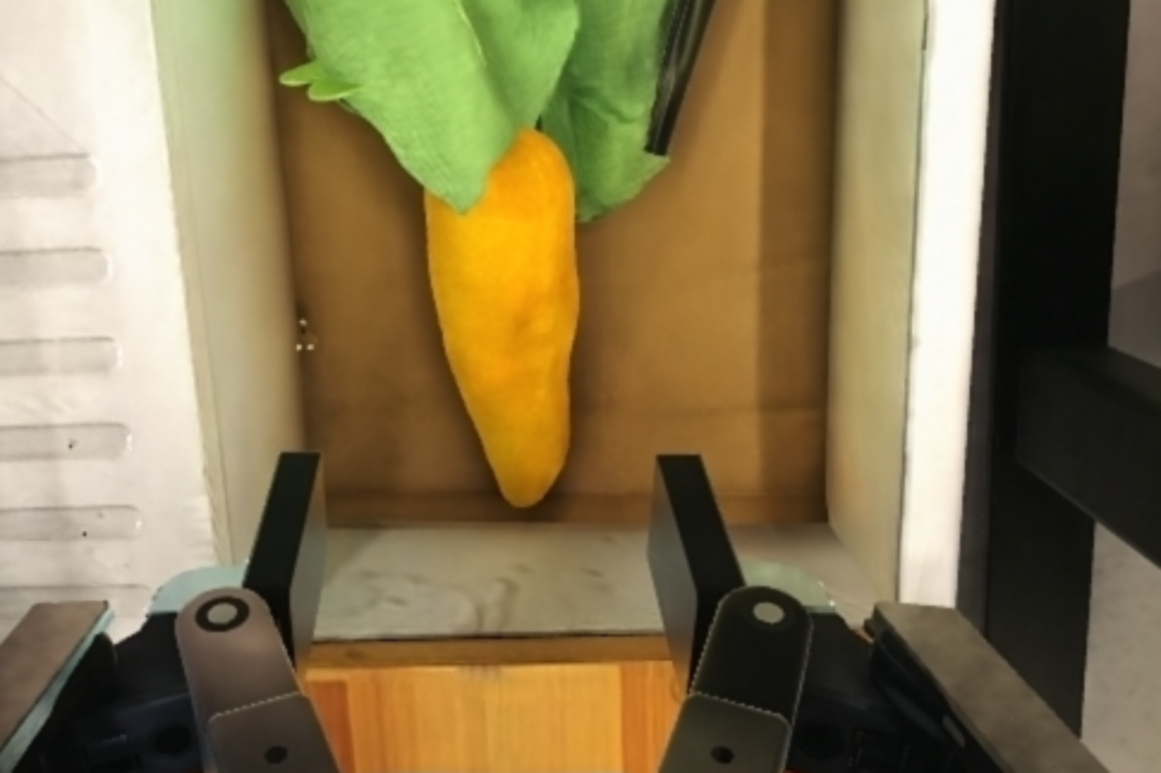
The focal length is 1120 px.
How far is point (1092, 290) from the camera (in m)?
0.730
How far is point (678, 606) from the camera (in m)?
0.164
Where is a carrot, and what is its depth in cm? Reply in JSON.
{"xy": [513, 230], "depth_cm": 25.7}
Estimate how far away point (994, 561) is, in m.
0.782
